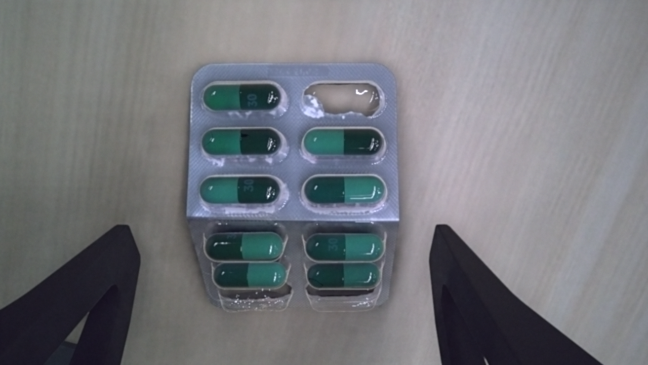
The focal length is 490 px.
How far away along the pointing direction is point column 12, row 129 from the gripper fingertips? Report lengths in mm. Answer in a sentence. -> Projected onto the approach axis, the distance from the fingertips to point column 12, row 129 comes to 30 millimeters.
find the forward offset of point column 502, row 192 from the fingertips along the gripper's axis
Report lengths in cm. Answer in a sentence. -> Looking down the gripper's axis, the fingertips are behind point column 502, row 192 by 2.3 centimeters.
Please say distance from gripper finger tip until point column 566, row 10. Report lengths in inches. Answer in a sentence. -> From the end effector fingertips to point column 566, row 10 it is 3.9 inches.
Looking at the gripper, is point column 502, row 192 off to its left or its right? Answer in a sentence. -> To center on point column 502, row 192, the arm must translate right.
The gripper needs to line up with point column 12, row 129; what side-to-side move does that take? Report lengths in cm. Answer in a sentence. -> Laterally, point column 12, row 129 lies away from the gripper tips by 7.9 centimeters left.
